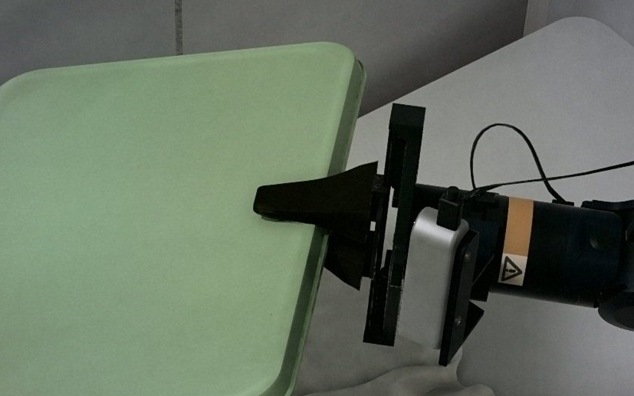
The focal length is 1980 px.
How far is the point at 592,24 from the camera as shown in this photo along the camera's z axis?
1.779 meters

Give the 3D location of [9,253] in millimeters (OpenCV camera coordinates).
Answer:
(-183, 33, 1177)

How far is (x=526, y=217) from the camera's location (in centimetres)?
112.9

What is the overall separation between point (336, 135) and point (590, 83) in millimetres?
563

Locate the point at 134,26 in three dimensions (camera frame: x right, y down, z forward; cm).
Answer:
(-13.5, -12.7, 146.5)

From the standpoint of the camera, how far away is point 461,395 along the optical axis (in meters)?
1.454

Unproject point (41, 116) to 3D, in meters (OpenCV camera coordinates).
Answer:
(-0.181, -0.053, 1.301)

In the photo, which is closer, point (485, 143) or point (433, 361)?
point (433, 361)

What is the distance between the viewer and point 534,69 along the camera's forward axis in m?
1.735

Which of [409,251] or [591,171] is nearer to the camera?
[409,251]

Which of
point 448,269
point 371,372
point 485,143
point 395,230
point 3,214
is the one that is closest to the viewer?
point 448,269

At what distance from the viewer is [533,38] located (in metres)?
1.763

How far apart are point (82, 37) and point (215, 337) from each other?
0.428 m

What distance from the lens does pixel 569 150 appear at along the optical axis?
1665 millimetres

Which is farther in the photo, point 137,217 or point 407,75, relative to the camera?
point 407,75

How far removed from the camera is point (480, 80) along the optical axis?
172.2 centimetres

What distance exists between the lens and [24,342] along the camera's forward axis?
1102mm

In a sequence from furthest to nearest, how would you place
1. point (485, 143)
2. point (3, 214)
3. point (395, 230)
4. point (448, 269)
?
point (485, 143) → point (3, 214) → point (395, 230) → point (448, 269)

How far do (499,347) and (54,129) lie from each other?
16.37 inches

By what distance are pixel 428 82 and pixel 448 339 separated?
2.416ft

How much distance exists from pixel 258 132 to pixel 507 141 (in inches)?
18.90

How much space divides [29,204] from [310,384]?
33.1 centimetres

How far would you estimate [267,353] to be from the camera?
1.051 m
